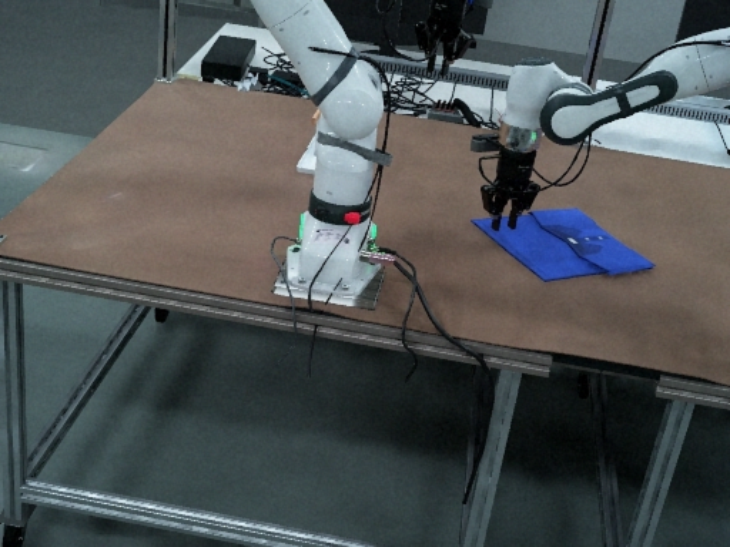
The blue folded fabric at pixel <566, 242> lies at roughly 7.7 feet from the camera.
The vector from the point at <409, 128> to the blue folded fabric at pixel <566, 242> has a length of 2.4 feet.
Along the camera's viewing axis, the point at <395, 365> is 10.7 feet out.
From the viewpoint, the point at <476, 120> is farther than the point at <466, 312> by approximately 3.2 feet.
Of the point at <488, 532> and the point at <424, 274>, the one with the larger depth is the point at <488, 532>.
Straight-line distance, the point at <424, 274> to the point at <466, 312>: 0.5 feet.
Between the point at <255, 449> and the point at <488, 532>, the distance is 2.1 feet.
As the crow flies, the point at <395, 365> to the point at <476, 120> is 2.6 feet.
